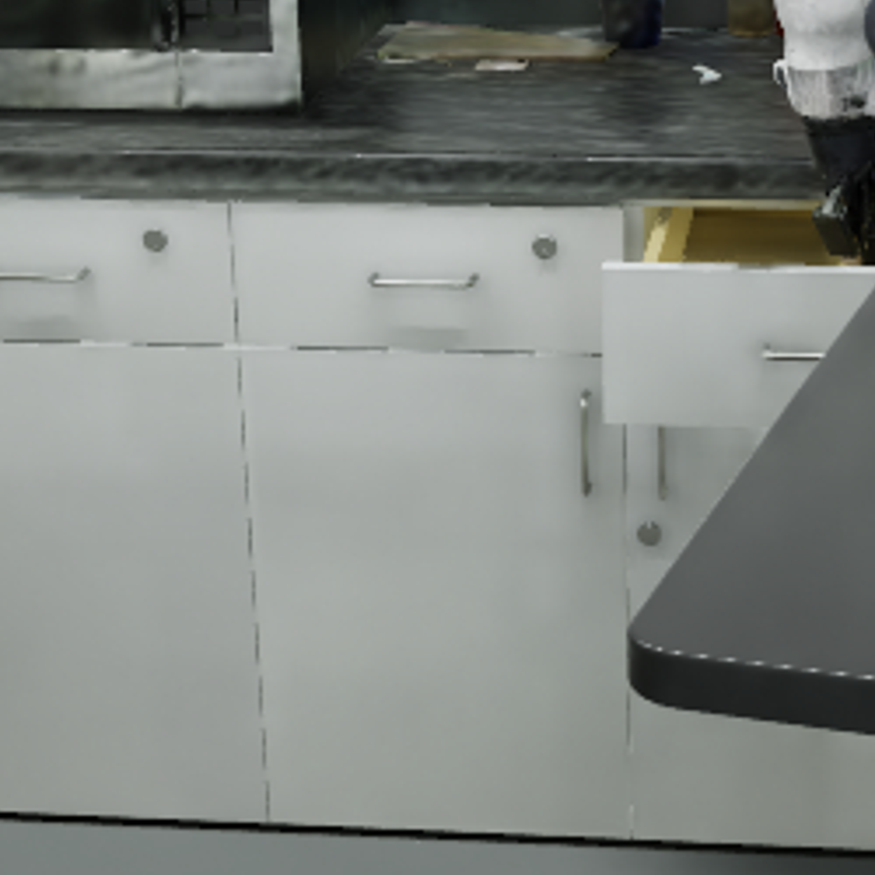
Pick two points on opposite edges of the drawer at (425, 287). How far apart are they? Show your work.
Real size ≈ 15.7 cm
Edge pixels: (424, 349), (427, 199)
Size in the image = √((427 − 424)² + (349 − 199)²) = 150 px
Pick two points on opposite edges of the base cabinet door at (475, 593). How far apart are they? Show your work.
Real size ≈ 39.8 cm
Edge pixels: (256, 593), (629, 593)
Size in the image = 629 − 256 = 373 px
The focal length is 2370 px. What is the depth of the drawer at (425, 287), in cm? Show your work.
Depth = focal length × real size / size in the image = 2370 × 15.7 / 150 = 248.1 cm
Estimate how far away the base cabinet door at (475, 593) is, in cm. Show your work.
Depth = focal length × real size / size in the image = 2370 × 39.8 / 373 = 252.9 cm
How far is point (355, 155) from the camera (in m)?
2.354
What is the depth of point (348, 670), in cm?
253.8
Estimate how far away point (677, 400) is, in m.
2.201
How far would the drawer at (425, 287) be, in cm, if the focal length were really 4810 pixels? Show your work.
Depth = focal length × real size / size in the image = 4810 × 15.7 / 150 = 503.4 cm
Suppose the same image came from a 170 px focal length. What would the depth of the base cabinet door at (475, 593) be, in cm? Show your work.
Depth = focal length × real size / size in the image = 170 × 39.8 / 373 = 18.1 cm
